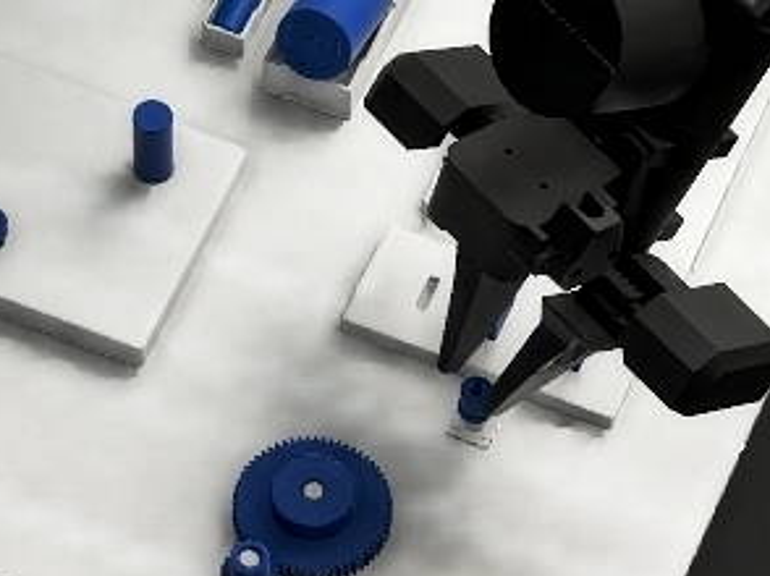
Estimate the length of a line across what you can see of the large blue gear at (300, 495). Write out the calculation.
Real span ≈ 6.1 cm
Endpoints: (260, 455), (369, 564)
Span in pixels = √((369 - 260)² + (564 - 455)²) = 154 px
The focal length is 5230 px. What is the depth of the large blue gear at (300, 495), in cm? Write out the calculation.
Depth = focal length × real span / span in pixels = 5230 × 6.1 / 154 = 207.2 cm
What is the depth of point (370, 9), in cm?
211.9
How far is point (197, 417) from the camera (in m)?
2.06
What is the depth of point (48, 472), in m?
2.04
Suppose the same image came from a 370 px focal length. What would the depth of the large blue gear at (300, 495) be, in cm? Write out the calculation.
Depth = focal length × real span / span in pixels = 370 × 6.1 / 154 = 14.7 cm
